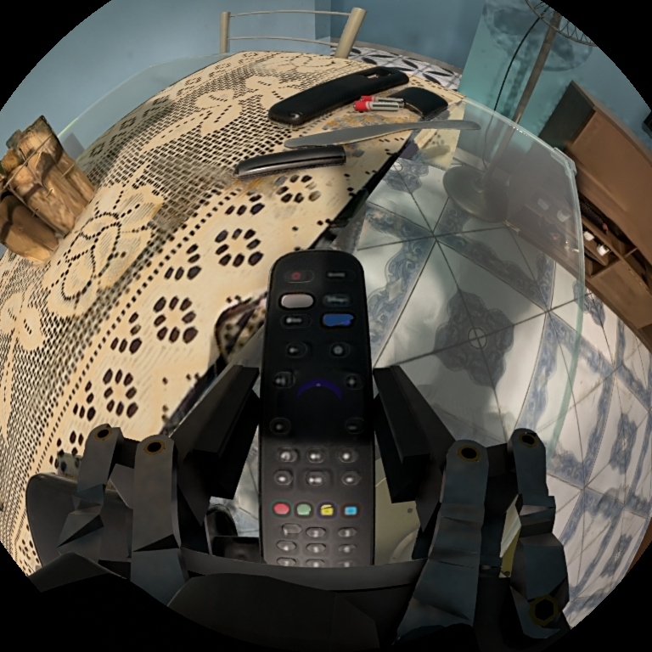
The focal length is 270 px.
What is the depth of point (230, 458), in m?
0.077
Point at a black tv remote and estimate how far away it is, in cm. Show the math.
Pixel: (337, 410)
Edges: (259, 407), (374, 407)
Apparent span = 374 - 259 = 115 px
Physical span ~ 4.9 cm
Depth = focal length * physical span / apparent span = 270 * 4.9 / 115 = 11.5 cm
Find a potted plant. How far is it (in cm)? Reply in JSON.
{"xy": [42, 225], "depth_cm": 13.1}
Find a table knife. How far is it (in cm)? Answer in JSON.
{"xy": [362, 132], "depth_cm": 18.3}
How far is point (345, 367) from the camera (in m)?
0.114
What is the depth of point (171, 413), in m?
0.123
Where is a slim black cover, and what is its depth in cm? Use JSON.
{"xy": [289, 158], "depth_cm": 16.5}
